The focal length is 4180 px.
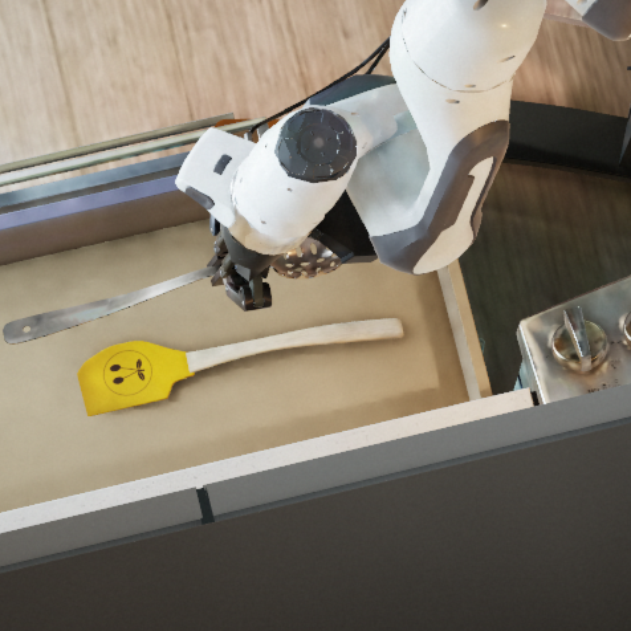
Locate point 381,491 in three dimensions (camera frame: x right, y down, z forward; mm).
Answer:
(35, 95, 2264)

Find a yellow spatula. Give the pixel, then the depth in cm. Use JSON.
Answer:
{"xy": [105, 371], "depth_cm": 406.8}

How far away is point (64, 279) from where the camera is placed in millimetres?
4093

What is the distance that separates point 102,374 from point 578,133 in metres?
0.890

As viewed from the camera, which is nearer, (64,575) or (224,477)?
(64,575)

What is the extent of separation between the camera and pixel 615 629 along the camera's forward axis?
224.9 cm

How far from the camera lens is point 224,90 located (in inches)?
192.62

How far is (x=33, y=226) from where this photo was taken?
13.069ft

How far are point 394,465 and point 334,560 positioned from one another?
6.1 cm

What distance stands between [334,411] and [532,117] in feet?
2.620

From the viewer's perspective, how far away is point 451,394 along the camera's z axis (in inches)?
160.31

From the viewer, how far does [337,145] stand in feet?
11.998

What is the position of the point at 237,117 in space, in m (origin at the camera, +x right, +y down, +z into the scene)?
(-0.091, -0.232, 4.885)

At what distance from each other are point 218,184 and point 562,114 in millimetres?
1053

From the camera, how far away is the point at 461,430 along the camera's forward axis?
2275 millimetres

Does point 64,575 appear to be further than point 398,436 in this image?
No

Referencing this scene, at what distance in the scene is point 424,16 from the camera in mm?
3456
